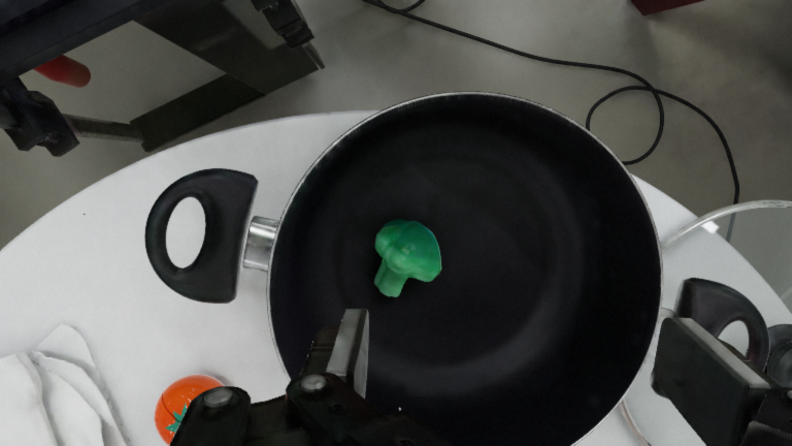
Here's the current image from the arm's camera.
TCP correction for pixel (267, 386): 149 mm left, 174 mm down
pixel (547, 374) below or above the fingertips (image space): below
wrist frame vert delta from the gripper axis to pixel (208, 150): 18 mm up
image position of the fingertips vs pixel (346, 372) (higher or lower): higher
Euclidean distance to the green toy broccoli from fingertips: 200 mm
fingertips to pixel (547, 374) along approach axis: 210 mm
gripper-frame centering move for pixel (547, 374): 77 mm right, 152 mm down
